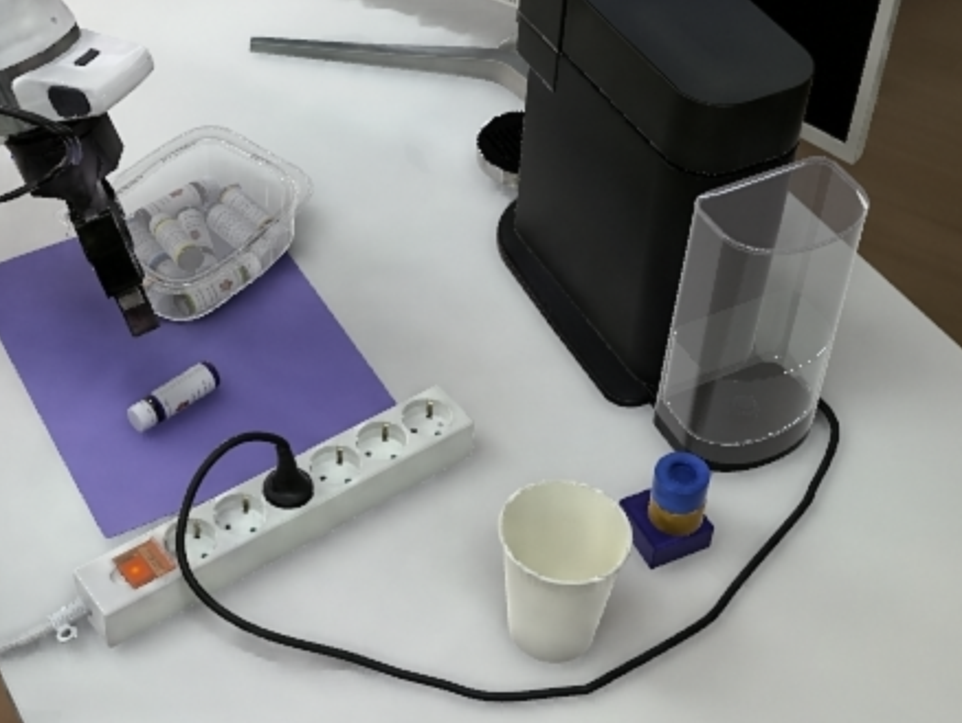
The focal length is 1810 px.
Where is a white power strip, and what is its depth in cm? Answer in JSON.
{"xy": [255, 537], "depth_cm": 129.0}
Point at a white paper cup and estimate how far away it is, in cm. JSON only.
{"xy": [556, 576], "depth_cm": 128.0}
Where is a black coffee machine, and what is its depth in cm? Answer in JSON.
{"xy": [631, 108], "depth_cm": 129.1}
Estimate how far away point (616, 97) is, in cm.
130.7
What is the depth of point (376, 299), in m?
1.51
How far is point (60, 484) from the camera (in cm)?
138.4
